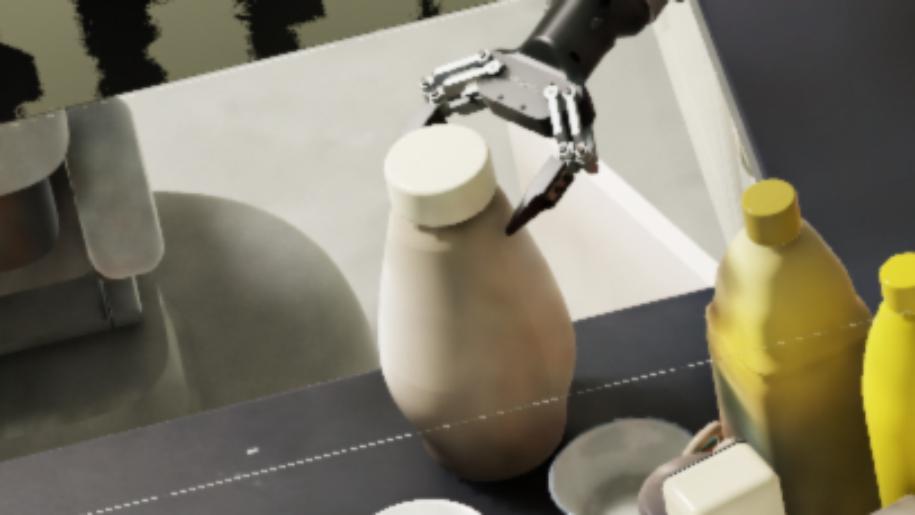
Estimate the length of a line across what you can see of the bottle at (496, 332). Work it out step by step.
Real size ≈ 13.1 cm
Edge pixels: (380, 357), (570, 317)
Size in pixels = sqrt((570 - 380)^2 + (357 - 317)^2) = 194 px
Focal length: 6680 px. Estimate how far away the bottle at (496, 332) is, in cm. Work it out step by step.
Distance = focal length * real size / size in pixels = 6680 * 13.1 / 194 = 451.1 cm
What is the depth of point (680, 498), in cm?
420.6
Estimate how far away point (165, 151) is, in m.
6.096
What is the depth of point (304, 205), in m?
6.004
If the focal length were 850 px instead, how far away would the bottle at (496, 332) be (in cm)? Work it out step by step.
Distance = focal length * real size / size in pixels = 850 * 13.1 / 194 = 57.4 cm
